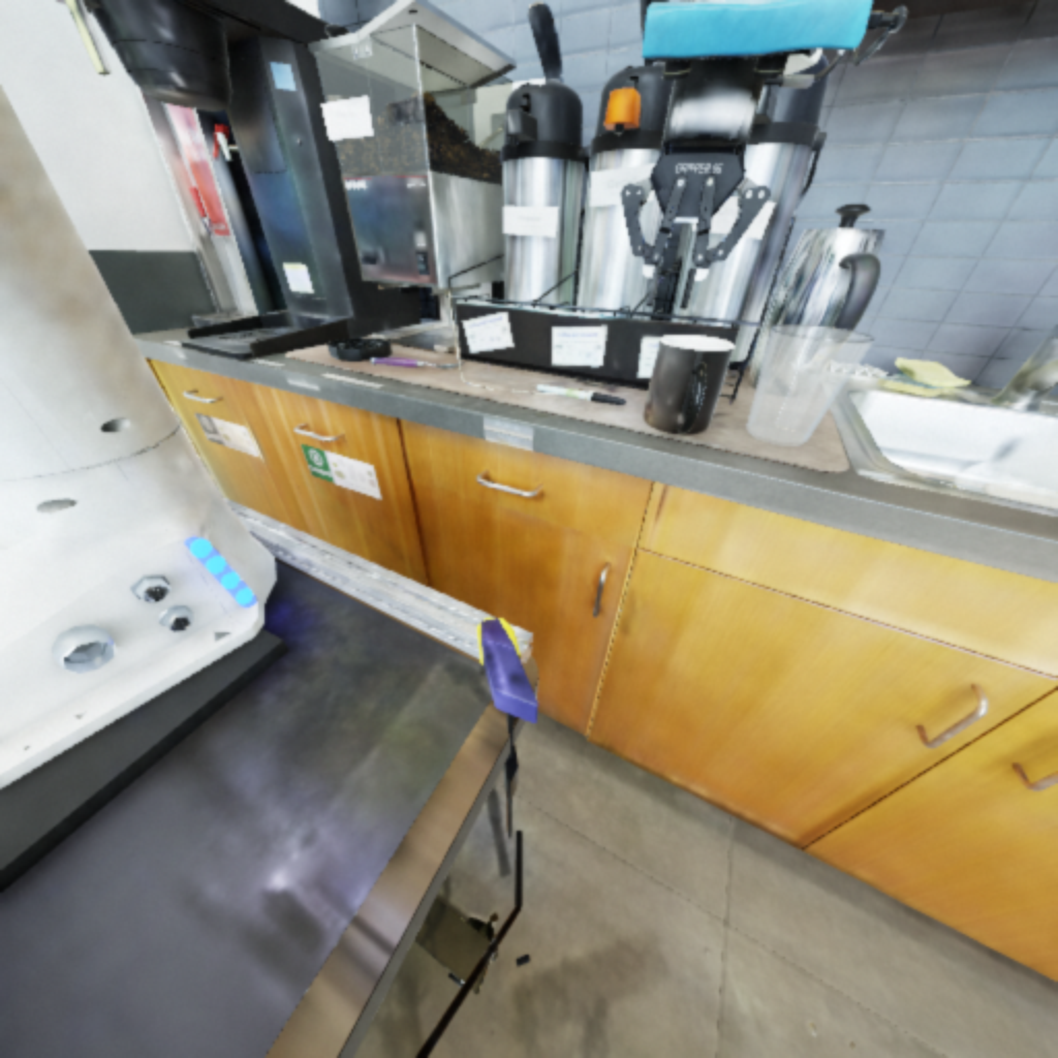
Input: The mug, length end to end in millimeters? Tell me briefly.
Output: Estimated 128 mm.
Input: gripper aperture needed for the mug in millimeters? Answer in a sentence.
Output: I'd say 81 mm.
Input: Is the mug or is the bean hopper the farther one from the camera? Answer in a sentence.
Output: The bean hopper lies farther out.
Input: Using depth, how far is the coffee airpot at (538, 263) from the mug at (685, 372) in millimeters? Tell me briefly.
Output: Best guess: 471 mm.
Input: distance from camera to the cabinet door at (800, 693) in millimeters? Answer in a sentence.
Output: It's roughly 539 mm from the lens.
